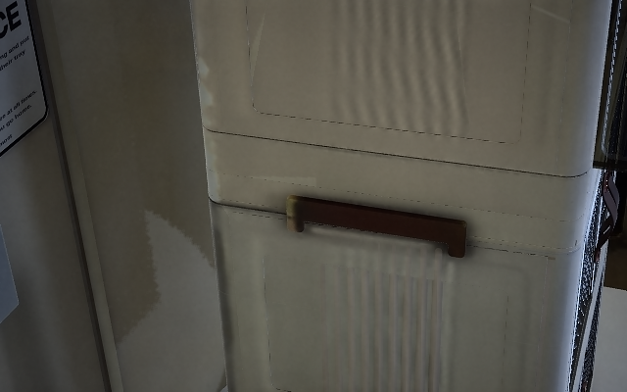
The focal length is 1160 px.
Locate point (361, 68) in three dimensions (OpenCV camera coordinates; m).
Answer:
(0.033, -0.087, 0.788)

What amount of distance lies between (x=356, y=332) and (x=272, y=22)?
0.266 m

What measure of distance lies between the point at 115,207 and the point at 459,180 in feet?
1.547

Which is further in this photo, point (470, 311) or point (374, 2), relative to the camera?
point (470, 311)

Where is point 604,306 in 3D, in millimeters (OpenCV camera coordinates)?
(403, 152, 1605)

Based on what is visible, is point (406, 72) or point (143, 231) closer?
point (406, 72)

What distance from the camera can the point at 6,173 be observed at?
0.991m

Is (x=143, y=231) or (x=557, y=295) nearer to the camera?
(x=557, y=295)

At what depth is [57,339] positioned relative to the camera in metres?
1.112

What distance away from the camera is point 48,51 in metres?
1.012

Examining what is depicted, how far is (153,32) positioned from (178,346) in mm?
388

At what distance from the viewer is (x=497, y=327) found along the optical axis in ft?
2.859

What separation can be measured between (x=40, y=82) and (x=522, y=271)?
45.4 cm

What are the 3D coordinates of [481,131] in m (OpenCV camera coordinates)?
(0.114, -0.043, 0.786)

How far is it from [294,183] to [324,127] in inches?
2.25

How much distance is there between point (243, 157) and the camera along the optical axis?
85.8 cm

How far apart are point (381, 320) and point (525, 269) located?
0.419ft

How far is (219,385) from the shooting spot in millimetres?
1501

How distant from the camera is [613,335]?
5.095 ft

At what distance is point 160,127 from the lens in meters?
1.234

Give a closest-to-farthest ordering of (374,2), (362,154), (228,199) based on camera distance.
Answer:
(374,2) → (362,154) → (228,199)

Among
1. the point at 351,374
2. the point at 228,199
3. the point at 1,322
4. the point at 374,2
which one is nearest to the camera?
the point at 374,2

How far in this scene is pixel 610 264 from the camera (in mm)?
2886
